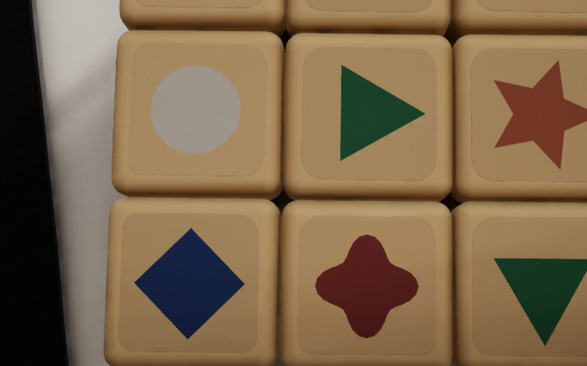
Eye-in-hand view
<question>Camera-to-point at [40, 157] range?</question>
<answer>15.8 cm</answer>
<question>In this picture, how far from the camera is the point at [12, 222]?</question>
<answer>15.7 cm</answer>
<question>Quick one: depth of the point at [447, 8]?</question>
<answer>10.5 cm</answer>
